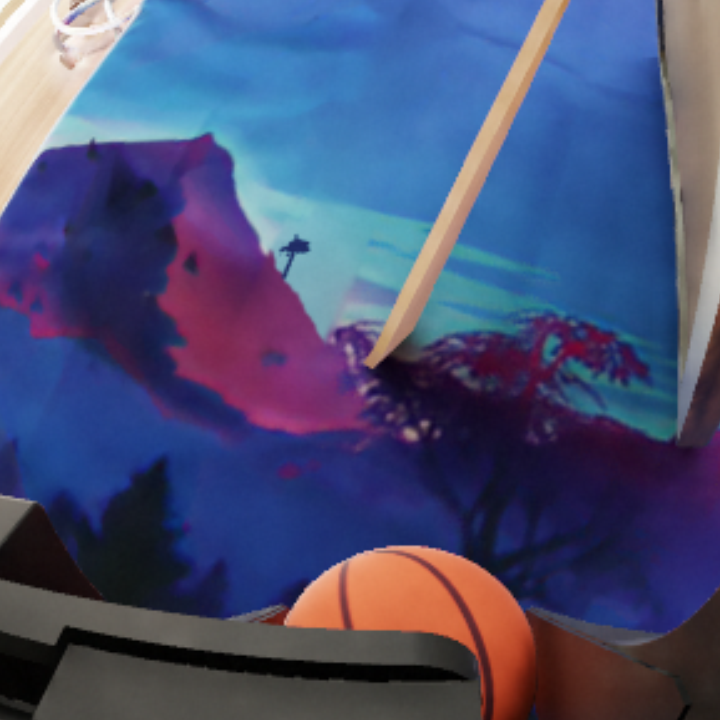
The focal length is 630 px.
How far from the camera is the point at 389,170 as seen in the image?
33.6 centimetres

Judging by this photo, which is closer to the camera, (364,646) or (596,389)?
(364,646)

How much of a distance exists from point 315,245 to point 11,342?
18.3 centimetres

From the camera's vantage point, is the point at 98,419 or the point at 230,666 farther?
the point at 98,419

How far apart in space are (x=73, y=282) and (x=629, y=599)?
33.0cm

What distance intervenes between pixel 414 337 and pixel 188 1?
0.292 meters

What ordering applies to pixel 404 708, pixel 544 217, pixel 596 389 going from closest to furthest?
pixel 404 708 → pixel 596 389 → pixel 544 217

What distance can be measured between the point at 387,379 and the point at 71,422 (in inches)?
6.54

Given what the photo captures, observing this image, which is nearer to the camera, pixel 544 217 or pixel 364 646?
pixel 364 646

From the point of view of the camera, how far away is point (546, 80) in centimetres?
34.8

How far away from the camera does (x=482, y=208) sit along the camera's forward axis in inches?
12.82

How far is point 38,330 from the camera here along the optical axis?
0.325m

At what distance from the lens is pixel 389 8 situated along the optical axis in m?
0.373

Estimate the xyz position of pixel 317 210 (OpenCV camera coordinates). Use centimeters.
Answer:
(-2.3, -8.0, 33.2)

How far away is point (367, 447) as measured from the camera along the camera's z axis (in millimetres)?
295

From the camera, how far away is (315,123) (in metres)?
0.349

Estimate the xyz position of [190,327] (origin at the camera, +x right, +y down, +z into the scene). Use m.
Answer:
(-0.087, -0.015, 0.319)

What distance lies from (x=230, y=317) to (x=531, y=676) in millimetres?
238

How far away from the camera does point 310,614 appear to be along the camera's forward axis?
0.422 ft

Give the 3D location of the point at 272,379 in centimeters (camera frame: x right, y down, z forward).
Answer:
(-4.2, 1.0, 30.8)

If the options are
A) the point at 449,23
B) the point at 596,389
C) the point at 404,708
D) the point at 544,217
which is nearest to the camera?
the point at 404,708

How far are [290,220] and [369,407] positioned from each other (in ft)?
0.360

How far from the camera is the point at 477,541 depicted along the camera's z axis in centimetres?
27.9
